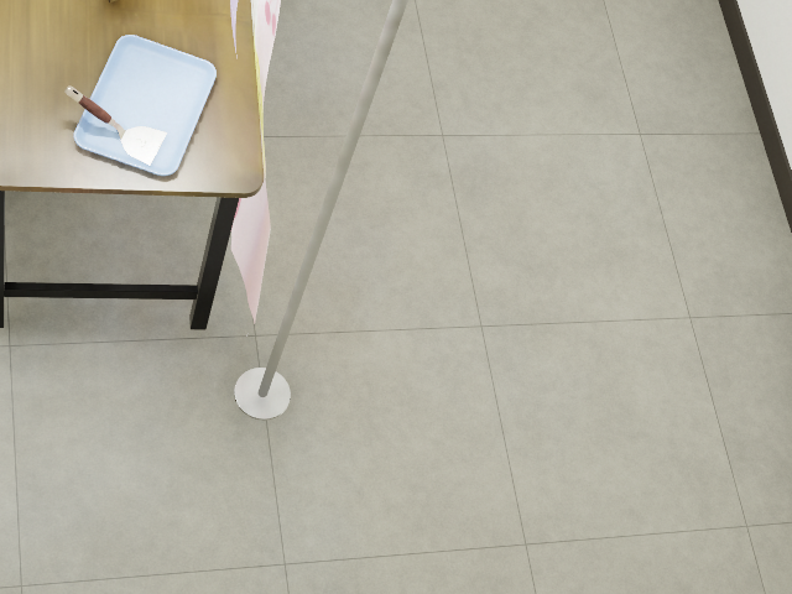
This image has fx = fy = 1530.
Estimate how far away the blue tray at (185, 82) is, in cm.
317.4
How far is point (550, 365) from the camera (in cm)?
401.0
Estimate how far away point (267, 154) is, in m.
4.13
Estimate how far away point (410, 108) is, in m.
4.31
